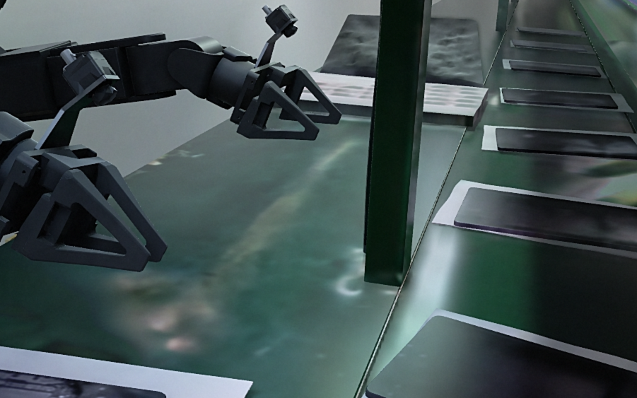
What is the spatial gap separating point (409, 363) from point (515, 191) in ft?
1.790

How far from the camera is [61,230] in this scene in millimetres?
592

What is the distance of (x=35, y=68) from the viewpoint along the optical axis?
3.500ft

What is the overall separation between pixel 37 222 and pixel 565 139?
1.049 meters

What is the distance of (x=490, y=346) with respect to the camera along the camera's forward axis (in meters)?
0.696

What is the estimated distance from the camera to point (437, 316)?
744 mm

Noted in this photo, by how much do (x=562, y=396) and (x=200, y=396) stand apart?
258mm

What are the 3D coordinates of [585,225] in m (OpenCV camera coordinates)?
(0.311, 0.030, 1.015)

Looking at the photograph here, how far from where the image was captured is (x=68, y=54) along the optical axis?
60.7 centimetres

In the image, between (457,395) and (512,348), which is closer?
(457,395)

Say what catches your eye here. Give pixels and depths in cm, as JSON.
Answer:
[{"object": "white sheet", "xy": [623, 103], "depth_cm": 182.6}, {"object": "black panel", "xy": [568, 219], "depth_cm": 103.2}]

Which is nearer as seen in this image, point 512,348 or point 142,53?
point 512,348

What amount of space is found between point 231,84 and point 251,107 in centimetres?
6.3

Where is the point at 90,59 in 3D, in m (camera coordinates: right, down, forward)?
(-0.155, -0.095, 0.592)

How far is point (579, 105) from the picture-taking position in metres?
1.762

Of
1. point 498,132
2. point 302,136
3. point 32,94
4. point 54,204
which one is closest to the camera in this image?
point 54,204

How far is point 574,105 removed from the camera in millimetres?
1764

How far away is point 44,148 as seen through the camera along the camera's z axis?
60.1cm
